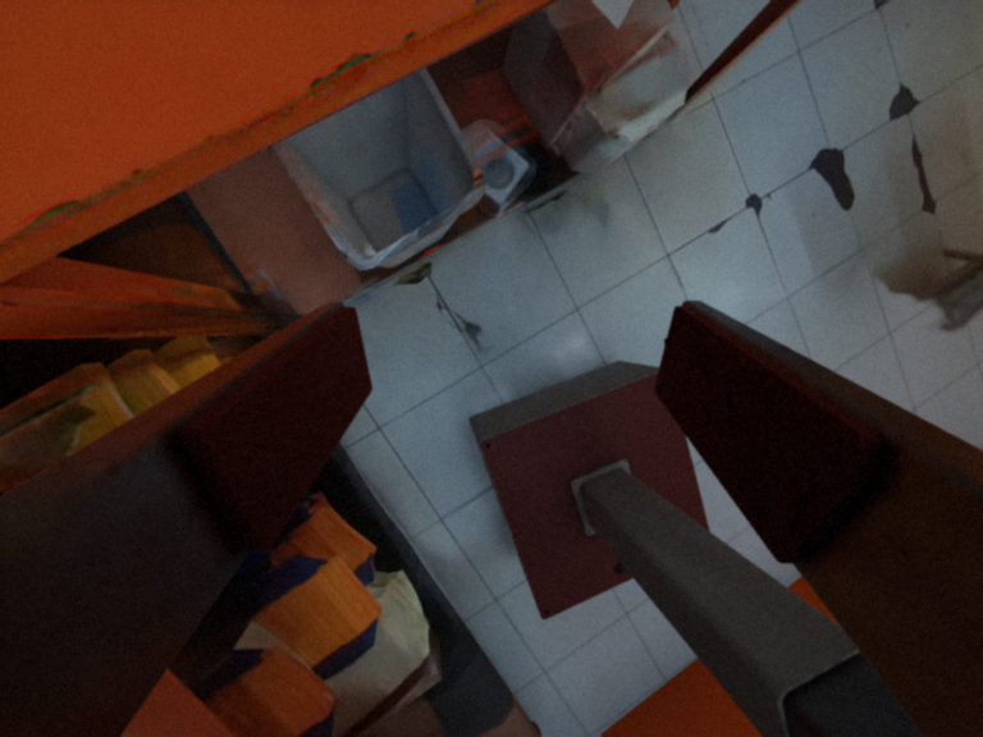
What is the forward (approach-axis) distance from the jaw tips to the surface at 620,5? Around 13 in forward.
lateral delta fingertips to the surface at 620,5 Something like 4 in to the right.
